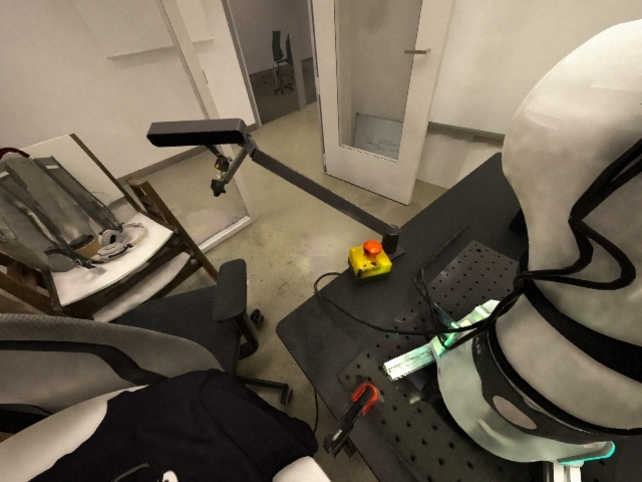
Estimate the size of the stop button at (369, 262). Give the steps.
True size ~ 9.0 cm
Edge pixels: (351, 271), (387, 255)
Size in the image = sqrt((387 - 351)**2 + (271 - 255)**2) = 39 px
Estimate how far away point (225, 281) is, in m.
0.743
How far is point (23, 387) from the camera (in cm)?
35.5
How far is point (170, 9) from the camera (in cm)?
104.3
